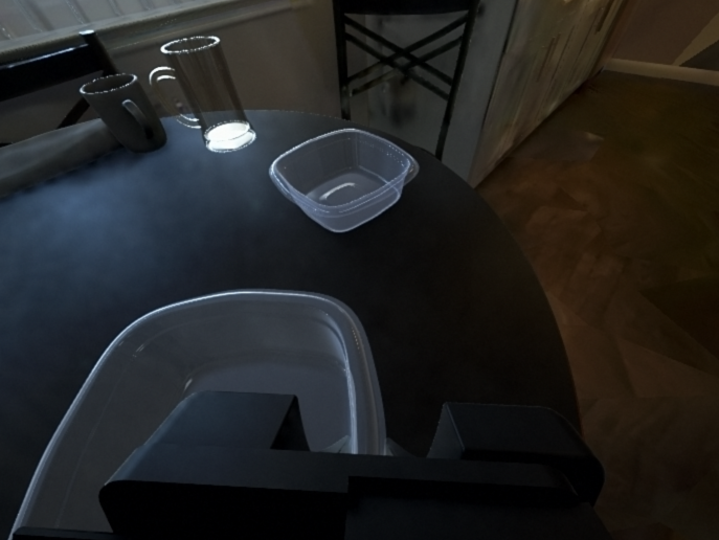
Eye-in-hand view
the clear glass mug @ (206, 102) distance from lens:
48.6 cm
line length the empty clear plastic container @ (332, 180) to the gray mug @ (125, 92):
38.3 cm
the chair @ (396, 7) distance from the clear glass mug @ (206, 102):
82.6 cm
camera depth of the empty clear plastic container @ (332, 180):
46.1 cm
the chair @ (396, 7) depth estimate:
95.1 cm
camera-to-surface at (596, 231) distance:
136.3 cm
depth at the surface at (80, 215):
44.8 cm
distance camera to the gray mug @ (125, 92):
48.9 cm
